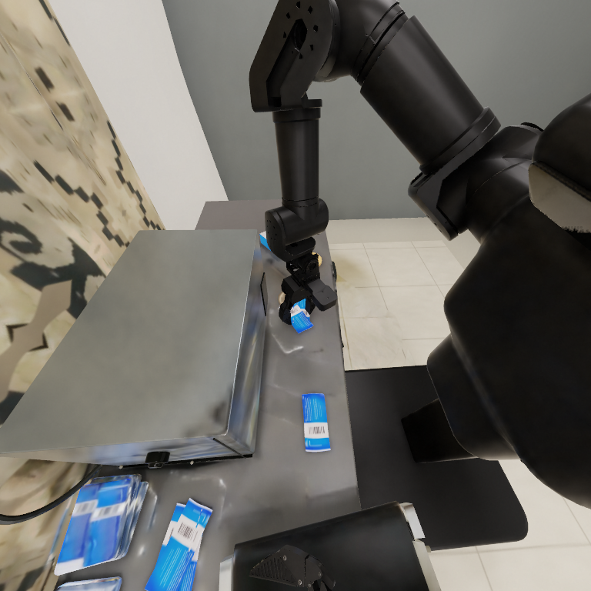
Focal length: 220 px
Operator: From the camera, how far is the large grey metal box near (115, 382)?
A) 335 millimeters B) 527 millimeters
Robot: A
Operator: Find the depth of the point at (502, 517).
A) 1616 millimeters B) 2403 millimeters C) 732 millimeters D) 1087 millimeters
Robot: C
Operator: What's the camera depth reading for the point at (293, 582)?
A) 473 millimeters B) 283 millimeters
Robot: B
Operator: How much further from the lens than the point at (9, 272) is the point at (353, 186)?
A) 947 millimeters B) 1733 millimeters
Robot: B
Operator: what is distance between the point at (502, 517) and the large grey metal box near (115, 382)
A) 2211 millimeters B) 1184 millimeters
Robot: B
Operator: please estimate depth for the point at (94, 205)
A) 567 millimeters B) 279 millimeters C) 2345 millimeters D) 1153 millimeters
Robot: A
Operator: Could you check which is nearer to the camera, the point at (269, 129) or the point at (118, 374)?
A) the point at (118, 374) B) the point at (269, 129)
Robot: A
